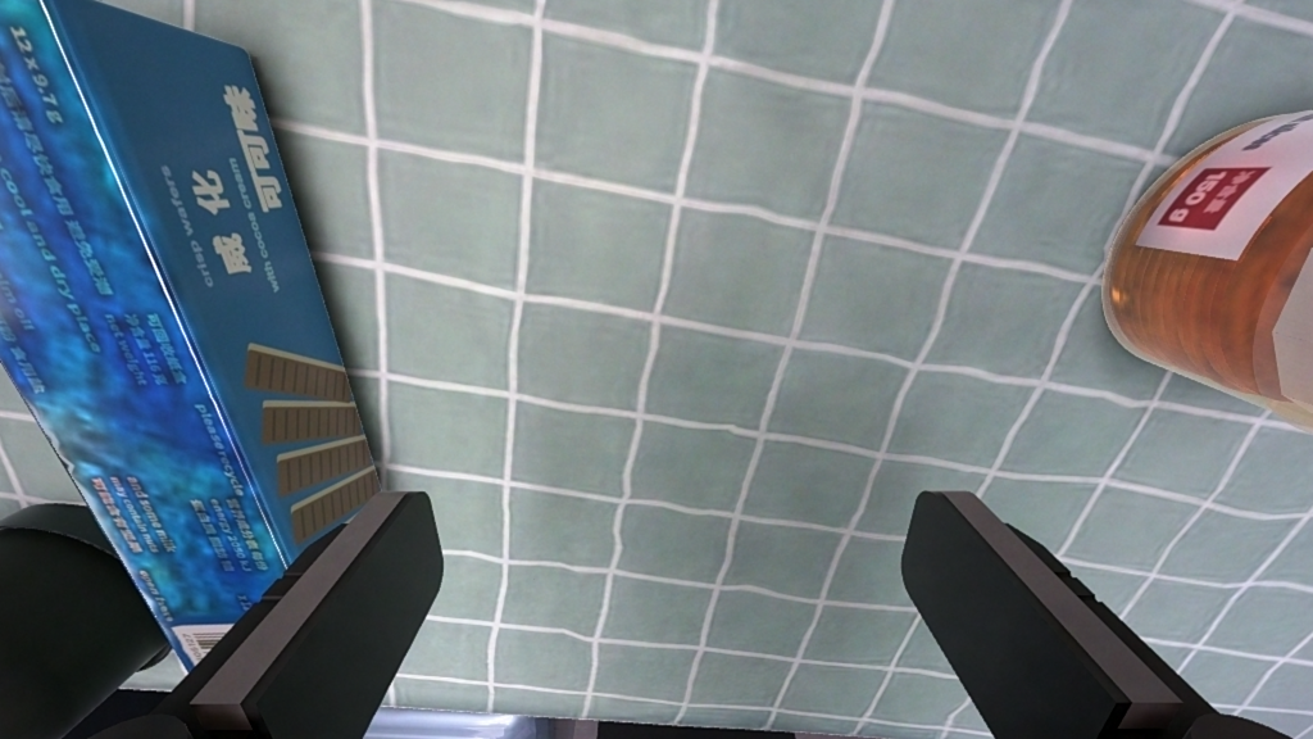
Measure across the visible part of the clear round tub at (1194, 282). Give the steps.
True size ≈ 7.2 cm
Opposite edges: (1181, 374), (1233, 128)
Size in the image = √((1233 - 1181)² + (374 - 128)²) = 251 px
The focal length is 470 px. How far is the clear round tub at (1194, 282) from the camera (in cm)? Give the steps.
Depth = focal length · true size / size in the image = 470 · 7.2 / 251 = 13.5 cm
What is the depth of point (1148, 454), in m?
0.188
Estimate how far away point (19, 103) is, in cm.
9.4
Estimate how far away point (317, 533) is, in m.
0.152
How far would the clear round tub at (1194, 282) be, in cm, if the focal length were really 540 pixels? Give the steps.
Depth = focal length · true size / size in the image = 540 · 7.2 / 251 = 15.5 cm
